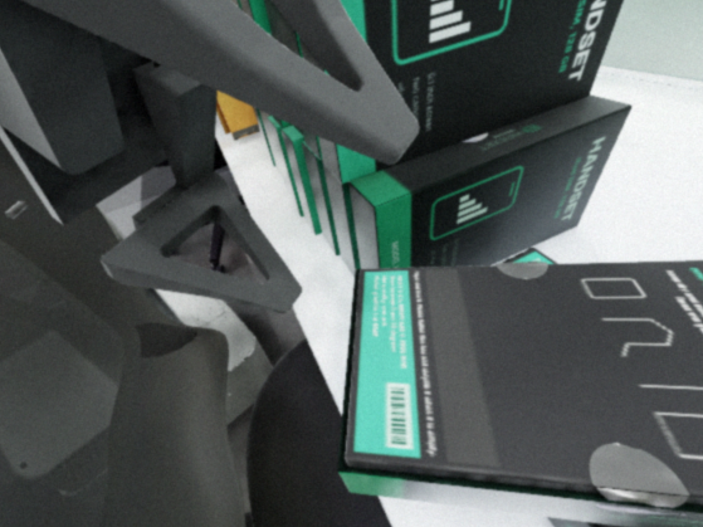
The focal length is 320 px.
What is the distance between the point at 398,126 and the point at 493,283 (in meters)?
0.129

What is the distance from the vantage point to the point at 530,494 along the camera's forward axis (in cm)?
11.6

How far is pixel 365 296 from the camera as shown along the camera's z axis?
17.7 cm

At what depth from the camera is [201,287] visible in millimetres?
129

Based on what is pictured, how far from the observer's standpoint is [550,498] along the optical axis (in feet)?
0.384

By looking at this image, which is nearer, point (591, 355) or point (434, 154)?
point (591, 355)

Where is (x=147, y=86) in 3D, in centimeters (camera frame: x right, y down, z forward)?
(-7.5, -6.4, 11.0)

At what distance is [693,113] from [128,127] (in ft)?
1.971

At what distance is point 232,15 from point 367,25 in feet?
0.442

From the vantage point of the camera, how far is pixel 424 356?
0.489ft

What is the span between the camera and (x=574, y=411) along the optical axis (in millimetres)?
128

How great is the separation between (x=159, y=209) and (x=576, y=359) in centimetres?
19.0

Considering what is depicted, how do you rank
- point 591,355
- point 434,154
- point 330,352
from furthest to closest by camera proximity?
point 330,352, point 434,154, point 591,355

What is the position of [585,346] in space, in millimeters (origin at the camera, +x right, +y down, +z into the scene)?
(97, 35, 146)

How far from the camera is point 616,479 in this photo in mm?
113

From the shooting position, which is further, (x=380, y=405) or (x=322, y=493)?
(x=322, y=493)

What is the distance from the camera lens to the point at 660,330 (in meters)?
0.148
